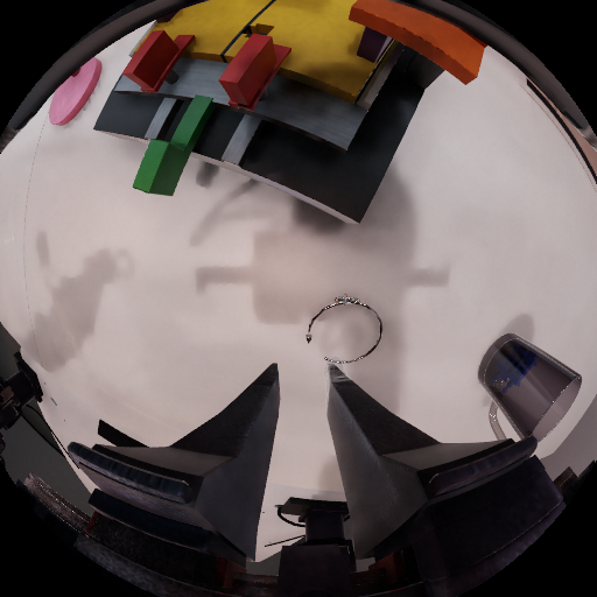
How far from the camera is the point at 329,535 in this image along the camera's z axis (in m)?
0.208

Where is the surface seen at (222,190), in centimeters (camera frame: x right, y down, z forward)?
(-5.0, -7.1, 13.7)

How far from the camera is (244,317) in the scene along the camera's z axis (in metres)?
0.165

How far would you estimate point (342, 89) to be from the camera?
2.76 inches

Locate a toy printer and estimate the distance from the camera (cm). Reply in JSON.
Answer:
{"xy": [279, 120], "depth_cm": 8.3}

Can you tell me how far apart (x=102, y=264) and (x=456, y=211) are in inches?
11.47

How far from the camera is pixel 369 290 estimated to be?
6.18 inches

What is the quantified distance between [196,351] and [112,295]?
3.74 inches

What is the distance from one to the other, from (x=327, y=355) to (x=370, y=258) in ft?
0.257

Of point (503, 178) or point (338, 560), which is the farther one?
point (503, 178)

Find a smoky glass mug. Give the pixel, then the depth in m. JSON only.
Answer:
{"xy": [526, 384], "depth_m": 0.112}

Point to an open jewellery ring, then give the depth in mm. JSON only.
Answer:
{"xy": [345, 300], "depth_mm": 149}

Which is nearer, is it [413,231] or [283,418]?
[413,231]

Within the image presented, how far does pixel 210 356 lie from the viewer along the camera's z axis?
17.7cm

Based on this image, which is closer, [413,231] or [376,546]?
[376,546]

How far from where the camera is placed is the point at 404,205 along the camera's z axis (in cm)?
13.8

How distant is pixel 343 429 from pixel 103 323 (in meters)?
0.232

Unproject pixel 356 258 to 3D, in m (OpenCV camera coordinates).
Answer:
(0.038, -0.027, 0.150)

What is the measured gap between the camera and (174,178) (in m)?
0.091

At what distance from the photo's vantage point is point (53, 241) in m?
0.145
